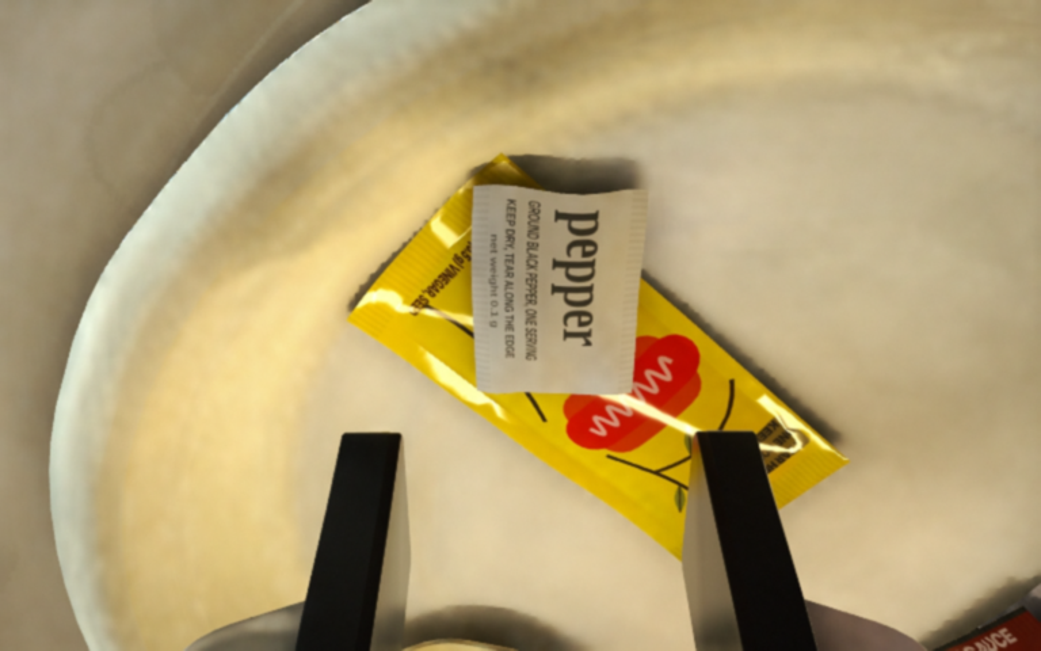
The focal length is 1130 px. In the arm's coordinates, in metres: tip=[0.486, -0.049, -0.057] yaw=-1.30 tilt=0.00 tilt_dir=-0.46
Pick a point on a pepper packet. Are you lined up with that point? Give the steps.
Pepper packet: at (534, 296)
Spot straight below the gripper: (542, 309)
Offset right in the picture ≈ -0.001 m
Offset up in the picture ≈ 0.002 m
Picture right, in the arm's axes = (cos(yaw), sin(yaw)) = (cos(-1.30), sin(-1.30)) = (0.267, -0.964)
Picture up, in the arm's axes = (-sin(yaw), cos(yaw)) = (0.964, 0.267)
Move = offset right × picture right + offset up × picture up = -0.001 × (0.267, -0.964) + 0.002 × (0.964, 0.267) = (0.002, 0.001) m
Goal = tip + move = (0.486, -0.049) + (0.002, 0.001) = (0.488, -0.048) m
Distance to move = √(0.002² + 0.001²) = 0.002 m
Lined up (within 0.02 m)? 0.002 < 0.02, so yes
